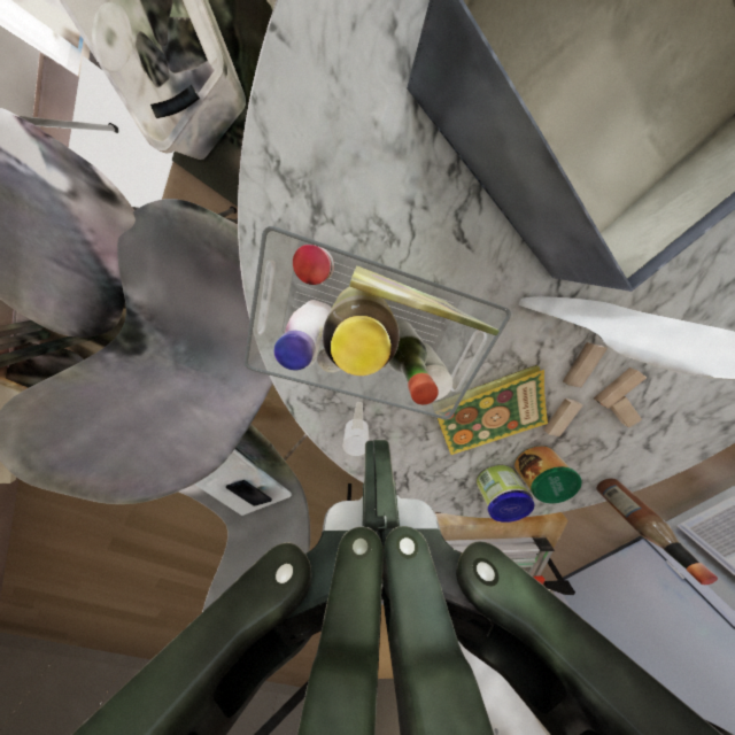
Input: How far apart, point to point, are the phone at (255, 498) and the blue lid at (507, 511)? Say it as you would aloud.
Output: Eight hundred fifty-seven millimetres
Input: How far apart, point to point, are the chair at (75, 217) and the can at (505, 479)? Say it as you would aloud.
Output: One thousand seventy-five millimetres
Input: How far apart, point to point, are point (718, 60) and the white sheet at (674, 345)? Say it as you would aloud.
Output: Three hundred forty millimetres
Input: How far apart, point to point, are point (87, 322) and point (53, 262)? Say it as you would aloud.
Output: One hundred forty-four millimetres
